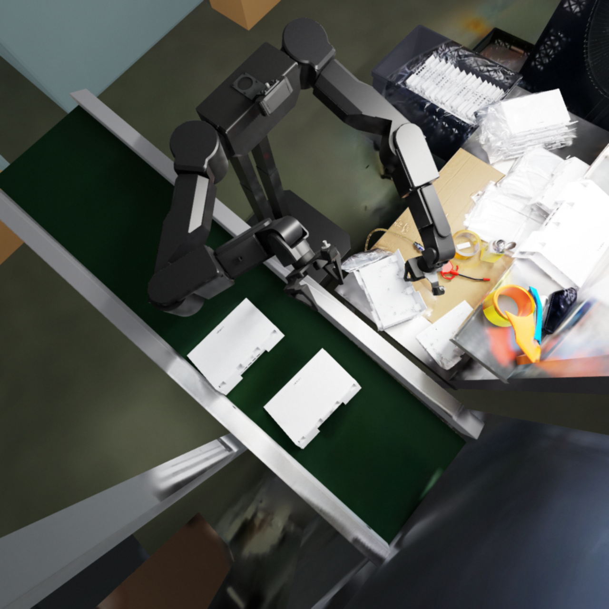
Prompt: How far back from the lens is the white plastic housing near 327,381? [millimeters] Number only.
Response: 888

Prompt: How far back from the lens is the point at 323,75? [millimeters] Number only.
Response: 862

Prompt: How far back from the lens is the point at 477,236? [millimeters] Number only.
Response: 1209

